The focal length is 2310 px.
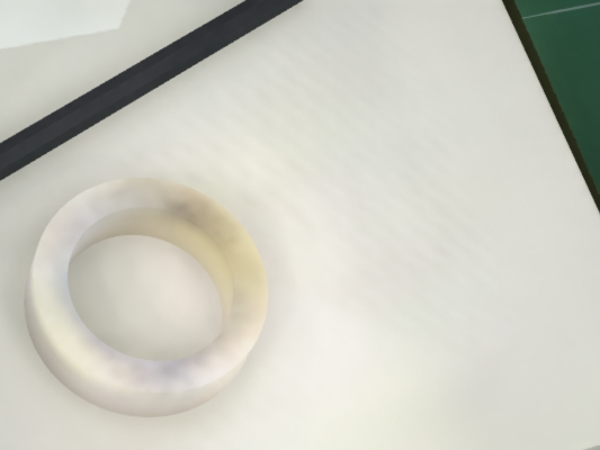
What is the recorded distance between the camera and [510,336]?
0.863 m

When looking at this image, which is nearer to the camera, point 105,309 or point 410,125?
point 105,309

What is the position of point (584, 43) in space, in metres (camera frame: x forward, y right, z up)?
(1.101, 0.135, 0.086)

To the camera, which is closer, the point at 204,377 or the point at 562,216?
the point at 204,377

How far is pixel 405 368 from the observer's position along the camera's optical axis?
84.6 centimetres

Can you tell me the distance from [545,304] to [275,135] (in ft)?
0.395

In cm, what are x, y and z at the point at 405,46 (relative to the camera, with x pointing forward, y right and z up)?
(91.4, 4.2, 7.0)

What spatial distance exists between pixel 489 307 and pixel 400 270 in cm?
3.6

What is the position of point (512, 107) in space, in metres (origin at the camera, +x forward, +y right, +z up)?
(0.912, 0.084, 0.046)

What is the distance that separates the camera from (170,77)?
0.871m

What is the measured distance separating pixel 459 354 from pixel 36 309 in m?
0.161

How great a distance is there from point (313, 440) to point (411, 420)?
38 mm

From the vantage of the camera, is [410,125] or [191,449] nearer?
[191,449]

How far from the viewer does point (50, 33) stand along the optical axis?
0.877 metres

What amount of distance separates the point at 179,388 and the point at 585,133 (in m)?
0.345

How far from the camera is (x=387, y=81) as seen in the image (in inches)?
35.58

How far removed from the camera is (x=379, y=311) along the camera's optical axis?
85.5 centimetres

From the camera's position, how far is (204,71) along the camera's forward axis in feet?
2.905

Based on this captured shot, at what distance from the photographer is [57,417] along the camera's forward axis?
80.4 centimetres

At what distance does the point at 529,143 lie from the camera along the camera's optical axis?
0.906 m

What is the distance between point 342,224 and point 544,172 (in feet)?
0.289
